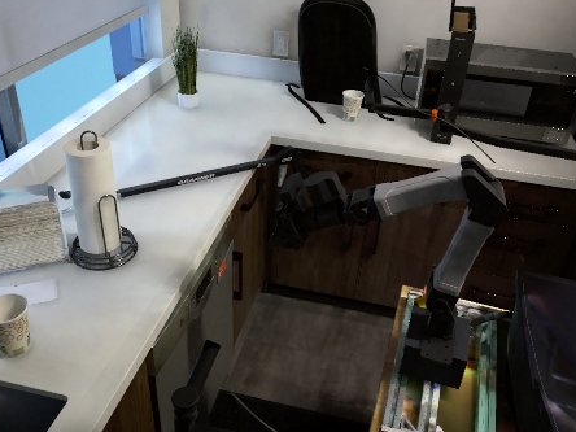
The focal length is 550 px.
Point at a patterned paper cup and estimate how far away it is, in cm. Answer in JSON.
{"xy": [1, 324], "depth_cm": 109.6}
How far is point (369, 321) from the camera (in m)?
2.541
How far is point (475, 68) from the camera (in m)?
2.102
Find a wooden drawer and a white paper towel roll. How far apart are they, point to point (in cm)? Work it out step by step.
Wooden drawer: at (531, 208), depth ≈ 205.9 cm
White paper towel roll: at (91, 186), depth ≈ 130.3 cm
Difference across the image ≈ 135.5 cm
Depth difference = 205.9 - 130.3 = 75.6 cm
Total distance = √(difference across the image² + depth difference²) = √(135.5² + 75.6²) = 155.2 cm
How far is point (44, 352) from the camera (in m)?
1.180
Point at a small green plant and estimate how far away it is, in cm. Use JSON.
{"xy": [186, 103], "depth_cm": 229.6}
